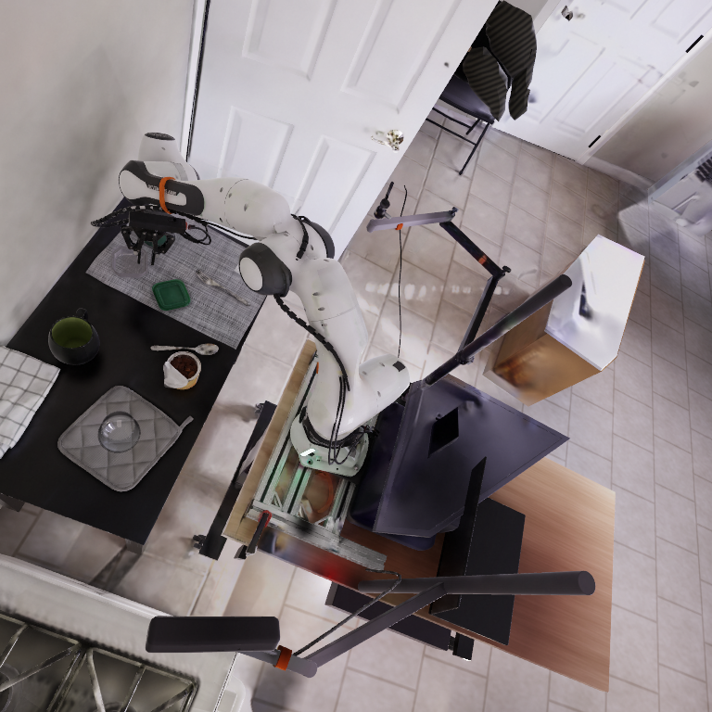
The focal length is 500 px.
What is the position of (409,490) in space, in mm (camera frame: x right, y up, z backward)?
(139, -352, -1299)

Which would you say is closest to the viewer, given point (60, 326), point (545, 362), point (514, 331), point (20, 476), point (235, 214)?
point (235, 214)

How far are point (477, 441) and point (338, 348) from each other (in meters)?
0.644

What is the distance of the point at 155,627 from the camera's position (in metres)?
0.625

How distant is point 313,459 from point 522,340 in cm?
151.6

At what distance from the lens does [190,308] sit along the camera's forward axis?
1.418m

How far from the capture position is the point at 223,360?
4.577ft

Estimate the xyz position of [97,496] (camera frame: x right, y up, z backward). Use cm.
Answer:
(-59.5, -32.4, -115.0)

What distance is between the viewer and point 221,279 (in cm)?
149.1

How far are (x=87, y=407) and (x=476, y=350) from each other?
95.2cm

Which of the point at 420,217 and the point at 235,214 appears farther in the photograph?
the point at 420,217

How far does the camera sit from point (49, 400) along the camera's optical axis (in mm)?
1192

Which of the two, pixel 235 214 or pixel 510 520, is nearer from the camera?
pixel 235 214

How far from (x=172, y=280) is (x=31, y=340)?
1.258 ft

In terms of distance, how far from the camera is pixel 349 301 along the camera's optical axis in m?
0.982

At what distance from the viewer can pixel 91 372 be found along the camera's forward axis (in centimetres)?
125.3

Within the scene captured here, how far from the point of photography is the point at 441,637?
1849 millimetres

